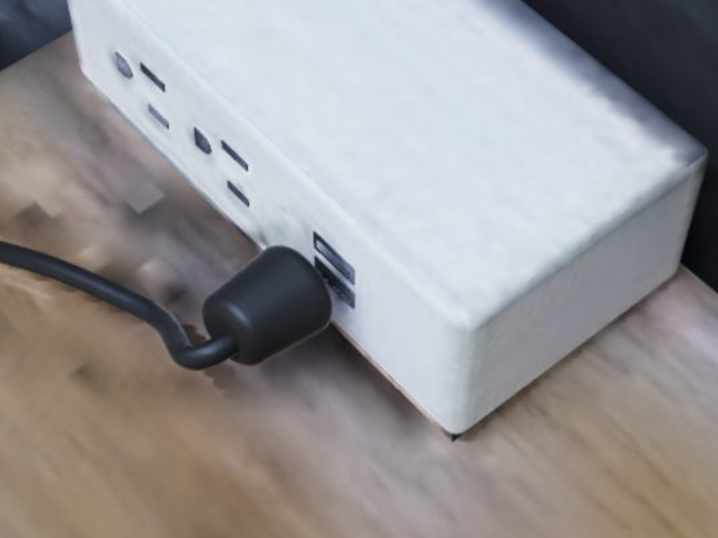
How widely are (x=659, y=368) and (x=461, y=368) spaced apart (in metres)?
0.059

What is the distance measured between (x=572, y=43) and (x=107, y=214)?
117mm

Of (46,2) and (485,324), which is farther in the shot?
(46,2)

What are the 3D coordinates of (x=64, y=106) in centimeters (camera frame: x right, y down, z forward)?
(-7.3, -4.0, 39.9)

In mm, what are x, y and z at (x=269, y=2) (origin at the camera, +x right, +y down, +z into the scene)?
(-19, -59, 353)

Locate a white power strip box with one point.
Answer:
(311,27)

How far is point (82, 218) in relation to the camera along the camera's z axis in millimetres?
379

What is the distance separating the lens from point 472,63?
34.2cm

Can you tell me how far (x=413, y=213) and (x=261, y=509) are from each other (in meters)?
0.071

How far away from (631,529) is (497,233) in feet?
0.228

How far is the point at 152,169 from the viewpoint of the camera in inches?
15.24

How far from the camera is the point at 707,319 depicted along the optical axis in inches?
14.12

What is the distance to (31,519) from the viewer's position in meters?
0.333

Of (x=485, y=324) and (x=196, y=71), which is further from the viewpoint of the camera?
(x=196, y=71)

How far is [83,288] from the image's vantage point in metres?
0.353

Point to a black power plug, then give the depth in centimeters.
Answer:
[284, 279], 32.5 centimeters

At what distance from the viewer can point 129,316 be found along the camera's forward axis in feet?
1.189

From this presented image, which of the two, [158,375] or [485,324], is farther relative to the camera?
[158,375]

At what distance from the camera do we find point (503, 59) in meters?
0.343
